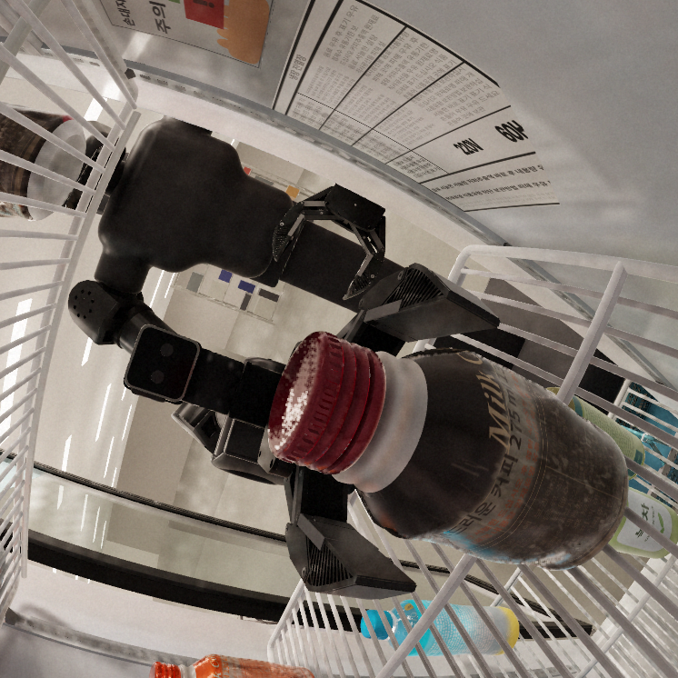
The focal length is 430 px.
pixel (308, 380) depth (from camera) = 11 cm
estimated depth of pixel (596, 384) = 91 cm
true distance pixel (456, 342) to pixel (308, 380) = 102 cm
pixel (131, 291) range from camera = 73 cm
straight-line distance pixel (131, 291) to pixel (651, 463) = 123 cm
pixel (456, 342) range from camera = 108 cm
